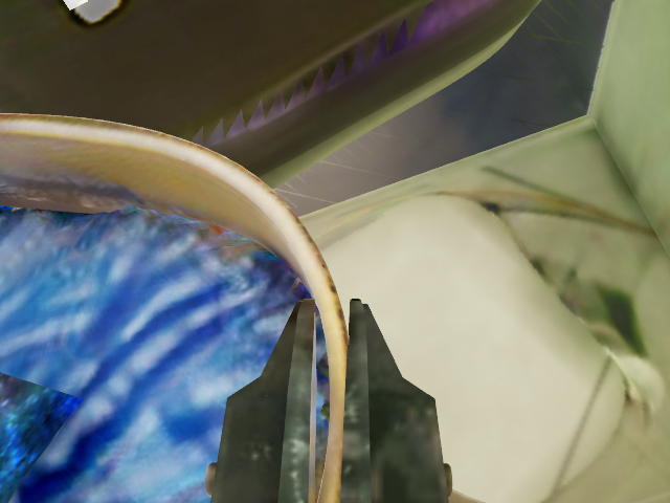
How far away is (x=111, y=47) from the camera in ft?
0.919

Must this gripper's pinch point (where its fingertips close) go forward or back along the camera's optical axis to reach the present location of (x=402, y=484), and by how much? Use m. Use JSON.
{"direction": "back", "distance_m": 0.050}

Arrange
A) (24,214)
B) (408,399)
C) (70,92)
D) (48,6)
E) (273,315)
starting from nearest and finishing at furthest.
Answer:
(408,399)
(273,315)
(24,214)
(70,92)
(48,6)

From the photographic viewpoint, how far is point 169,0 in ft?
0.935

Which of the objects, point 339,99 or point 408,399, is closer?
point 408,399

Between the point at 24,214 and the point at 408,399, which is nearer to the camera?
the point at 408,399

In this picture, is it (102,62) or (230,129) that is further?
(102,62)

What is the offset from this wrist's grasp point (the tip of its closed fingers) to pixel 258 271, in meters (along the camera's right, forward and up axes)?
(-0.018, 0.019, 0.006)

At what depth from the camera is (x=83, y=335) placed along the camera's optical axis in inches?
6.42

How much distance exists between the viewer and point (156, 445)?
147 mm

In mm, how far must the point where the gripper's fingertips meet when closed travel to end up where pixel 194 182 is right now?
42

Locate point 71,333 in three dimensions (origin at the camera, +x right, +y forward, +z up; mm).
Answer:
(-63, 164, -20)

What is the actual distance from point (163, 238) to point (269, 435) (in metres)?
0.081

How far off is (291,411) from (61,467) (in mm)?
73

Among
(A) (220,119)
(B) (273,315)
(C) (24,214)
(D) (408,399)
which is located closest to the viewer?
(D) (408,399)

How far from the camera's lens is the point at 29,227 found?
0.628 feet

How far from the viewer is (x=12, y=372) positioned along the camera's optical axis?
0.164 metres

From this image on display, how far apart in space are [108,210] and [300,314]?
0.284 feet

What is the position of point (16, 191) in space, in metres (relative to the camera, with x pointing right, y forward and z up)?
(-0.091, 0.195, 0.017)

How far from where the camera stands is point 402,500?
94 millimetres

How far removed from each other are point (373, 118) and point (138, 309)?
17.2 cm

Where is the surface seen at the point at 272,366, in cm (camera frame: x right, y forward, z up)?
(-1.1, 11.8, -2.0)

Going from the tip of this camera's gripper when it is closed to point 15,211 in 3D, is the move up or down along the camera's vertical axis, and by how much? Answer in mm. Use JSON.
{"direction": "up", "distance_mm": 22}

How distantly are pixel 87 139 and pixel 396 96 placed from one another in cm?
16.4

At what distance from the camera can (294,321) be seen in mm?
133

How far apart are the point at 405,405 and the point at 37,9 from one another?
0.884 ft

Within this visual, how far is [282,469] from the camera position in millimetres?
98
